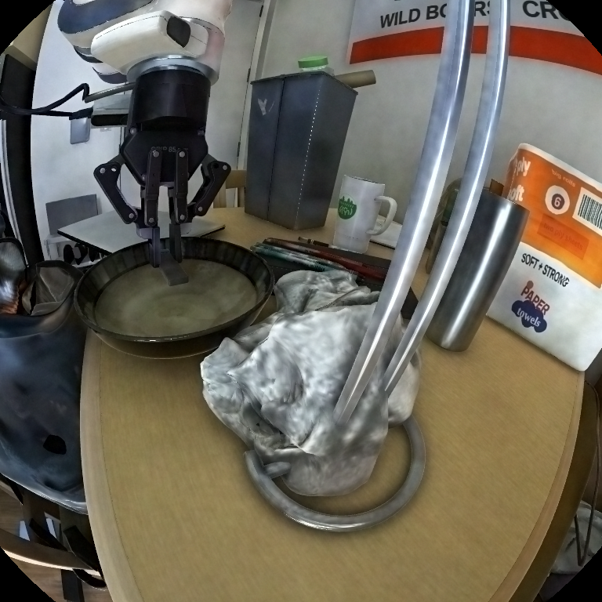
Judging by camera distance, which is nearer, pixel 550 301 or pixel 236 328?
pixel 236 328

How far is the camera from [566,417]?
194mm

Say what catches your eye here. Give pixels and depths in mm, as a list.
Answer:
- metal paper towel holder (447,89): 54 mm
- white mug (369,197): 456 mm
- grey bin (293,185): 541 mm

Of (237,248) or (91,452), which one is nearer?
(91,452)

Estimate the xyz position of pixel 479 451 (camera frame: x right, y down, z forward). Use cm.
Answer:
(15.5, 13.0, 17.0)

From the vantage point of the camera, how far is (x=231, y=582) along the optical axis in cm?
8.2

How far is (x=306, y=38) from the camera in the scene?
1042 millimetres

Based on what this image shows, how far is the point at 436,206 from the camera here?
0.076 metres

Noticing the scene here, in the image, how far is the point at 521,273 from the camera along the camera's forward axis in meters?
0.325

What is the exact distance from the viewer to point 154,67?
136mm

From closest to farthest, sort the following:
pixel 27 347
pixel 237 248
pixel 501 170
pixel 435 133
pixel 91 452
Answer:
pixel 435 133, pixel 91 452, pixel 27 347, pixel 237 248, pixel 501 170

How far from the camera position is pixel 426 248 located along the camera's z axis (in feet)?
2.214

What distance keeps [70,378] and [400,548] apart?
0.305 meters

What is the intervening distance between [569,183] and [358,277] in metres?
0.374

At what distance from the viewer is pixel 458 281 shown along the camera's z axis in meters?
0.257

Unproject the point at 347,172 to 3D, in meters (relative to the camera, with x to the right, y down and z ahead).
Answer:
(0.205, -0.566, 1.071)

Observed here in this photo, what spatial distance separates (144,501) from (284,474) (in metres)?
0.093

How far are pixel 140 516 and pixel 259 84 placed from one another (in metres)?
0.746
